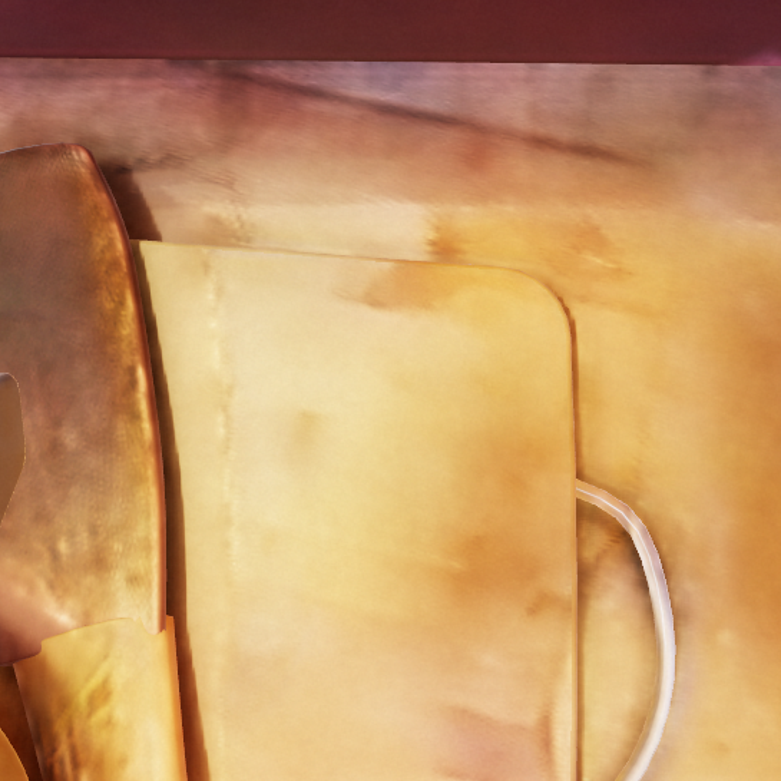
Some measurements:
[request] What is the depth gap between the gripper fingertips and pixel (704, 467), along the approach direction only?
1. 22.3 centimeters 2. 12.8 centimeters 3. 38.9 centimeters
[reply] 1
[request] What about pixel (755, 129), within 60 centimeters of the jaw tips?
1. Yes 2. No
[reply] 1
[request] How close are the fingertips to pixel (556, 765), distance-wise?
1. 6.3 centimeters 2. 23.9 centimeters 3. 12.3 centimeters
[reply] 2
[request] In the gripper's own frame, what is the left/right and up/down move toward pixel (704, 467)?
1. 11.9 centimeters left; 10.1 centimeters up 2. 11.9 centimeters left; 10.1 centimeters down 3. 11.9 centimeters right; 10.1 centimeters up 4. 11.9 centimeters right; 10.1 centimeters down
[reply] 4
